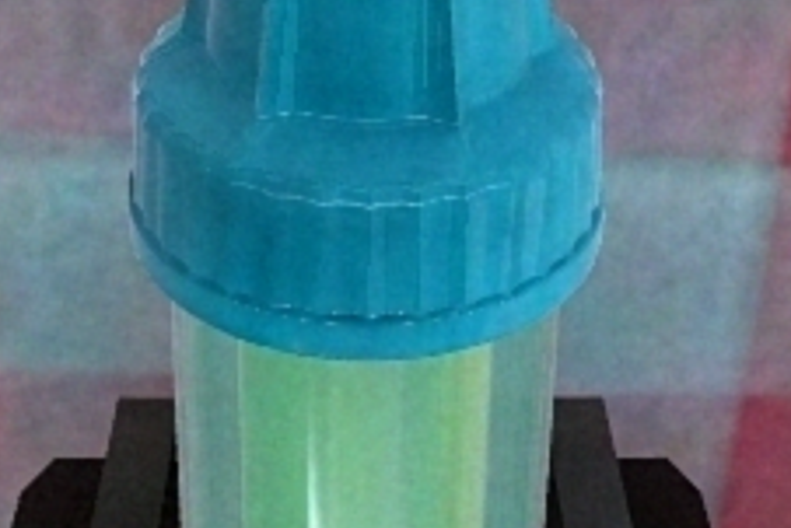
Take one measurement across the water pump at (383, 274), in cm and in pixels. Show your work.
True size ≈ 2.8 cm
Edge pixels: (147, 274), (588, 274)
Apparent size = 588 - 147 = 441 px
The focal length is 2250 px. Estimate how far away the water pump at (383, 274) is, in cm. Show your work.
Distance = focal length · true size / apparent size = 2250 · 2.8 / 441 = 14.3 cm
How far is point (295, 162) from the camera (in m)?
0.133
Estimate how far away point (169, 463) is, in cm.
17.3
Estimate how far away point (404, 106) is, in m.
0.134
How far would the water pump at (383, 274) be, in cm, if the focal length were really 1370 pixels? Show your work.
Distance = focal length · true size / apparent size = 1370 · 2.8 / 441 = 8.7 cm
